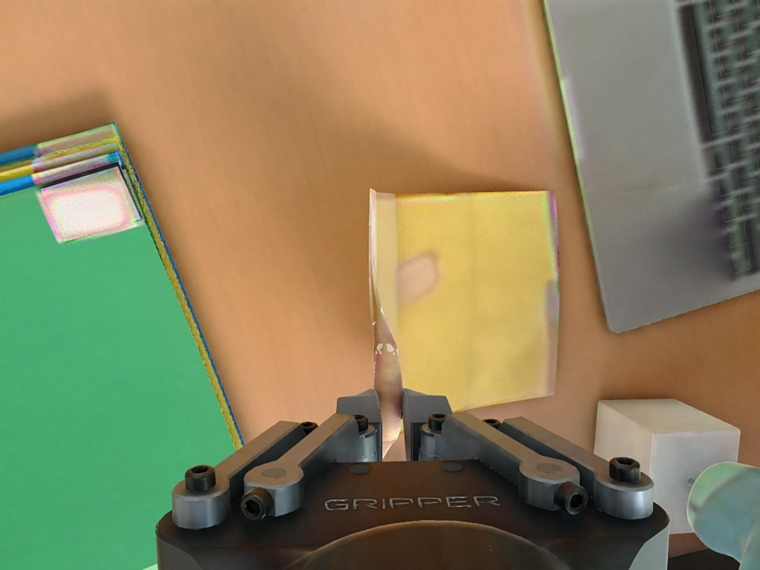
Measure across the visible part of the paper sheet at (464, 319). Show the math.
Real size ~ 14.5 cm
Edges: (464, 192), (464, 410)
Size in pixels = 410 - 192 = 218 px
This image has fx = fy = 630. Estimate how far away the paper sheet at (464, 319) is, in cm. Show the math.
Distance = focal length * real size / size in pixels = 630 * 14.5 / 218 = 41.9 cm
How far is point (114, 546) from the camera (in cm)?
37.3
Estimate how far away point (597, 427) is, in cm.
45.6
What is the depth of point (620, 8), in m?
0.418
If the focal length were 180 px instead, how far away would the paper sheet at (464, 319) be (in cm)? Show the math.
Distance = focal length * real size / size in pixels = 180 * 14.5 / 218 = 12.0 cm
